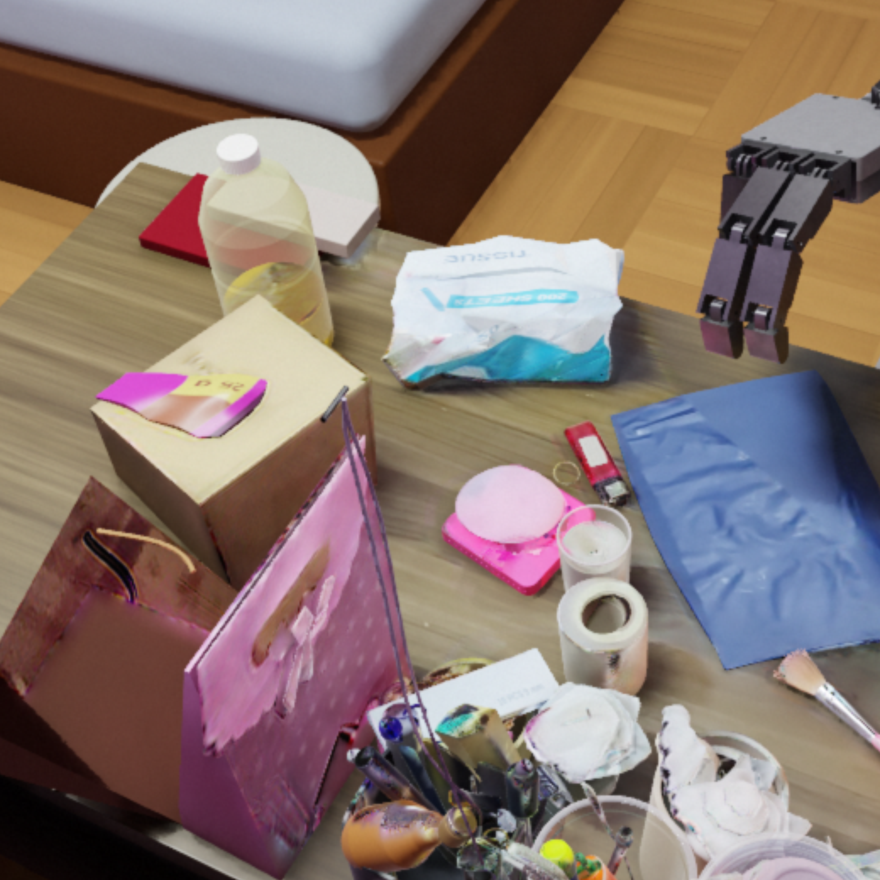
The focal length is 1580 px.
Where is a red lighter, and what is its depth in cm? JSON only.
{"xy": [613, 484], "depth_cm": 119.5}
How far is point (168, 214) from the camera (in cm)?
147.0
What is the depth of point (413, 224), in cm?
239.3
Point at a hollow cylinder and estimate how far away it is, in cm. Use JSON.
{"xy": [610, 606], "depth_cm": 106.4}
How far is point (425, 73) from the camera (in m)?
2.396
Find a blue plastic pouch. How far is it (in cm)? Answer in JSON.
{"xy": [784, 557], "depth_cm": 113.5}
